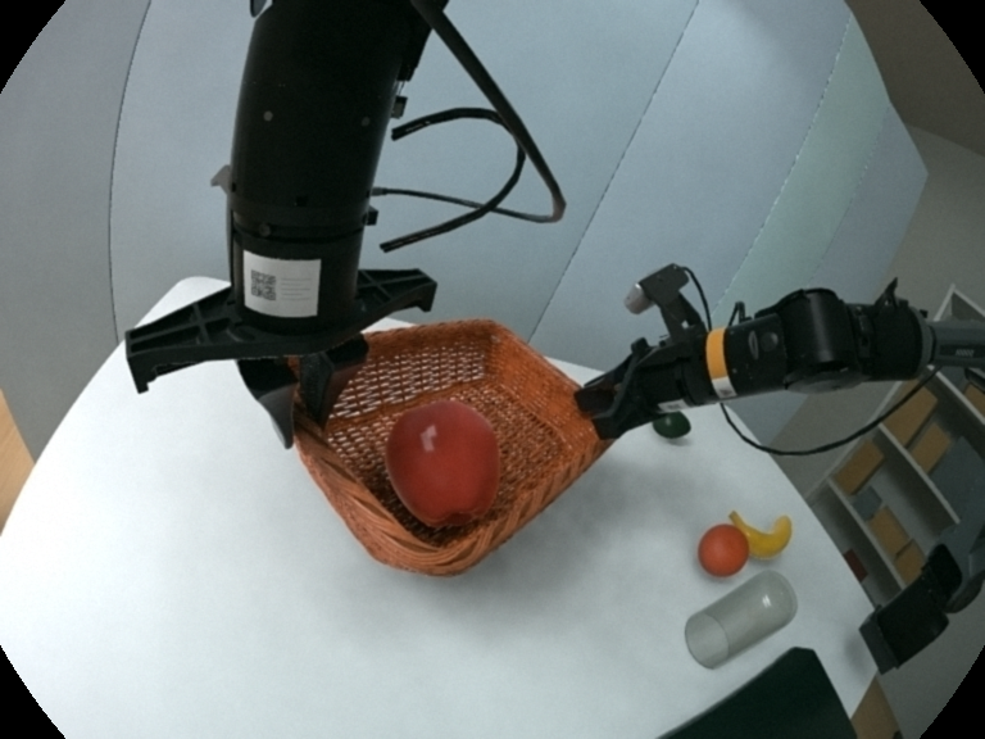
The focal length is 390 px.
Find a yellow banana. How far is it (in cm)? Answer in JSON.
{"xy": [761, 543], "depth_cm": 39.6}
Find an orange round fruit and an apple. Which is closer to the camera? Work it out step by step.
Orange round fruit: at (718, 547), depth ~ 34.7 cm
Apple: at (453, 463), depth ~ 21.9 cm
Comparison: 21.9 < 34.7
Closer: apple
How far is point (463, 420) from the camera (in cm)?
23.6
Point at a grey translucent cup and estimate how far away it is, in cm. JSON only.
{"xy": [761, 602], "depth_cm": 22.8}
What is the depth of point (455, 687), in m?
0.195
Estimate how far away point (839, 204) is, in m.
0.731
